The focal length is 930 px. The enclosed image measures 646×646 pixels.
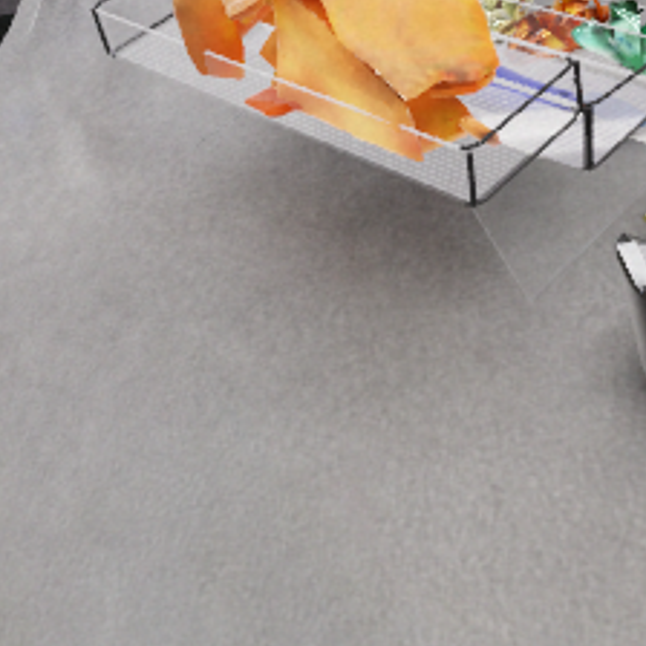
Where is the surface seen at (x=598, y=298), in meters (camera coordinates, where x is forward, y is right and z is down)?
(0.421, 0.128, -0.011)

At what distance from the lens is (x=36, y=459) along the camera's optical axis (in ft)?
1.427

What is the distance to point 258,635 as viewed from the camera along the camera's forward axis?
1.130 ft

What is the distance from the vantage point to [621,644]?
30.6cm

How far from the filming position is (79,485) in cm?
41.7

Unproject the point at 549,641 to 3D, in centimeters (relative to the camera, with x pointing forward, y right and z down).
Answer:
(31.4, 7.9, 11.2)

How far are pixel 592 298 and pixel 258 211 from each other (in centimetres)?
19.7

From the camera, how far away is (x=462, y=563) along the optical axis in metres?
0.344

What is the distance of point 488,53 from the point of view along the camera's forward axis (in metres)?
0.372

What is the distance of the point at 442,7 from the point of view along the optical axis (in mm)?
377

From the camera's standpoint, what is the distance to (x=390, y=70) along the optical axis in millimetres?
355
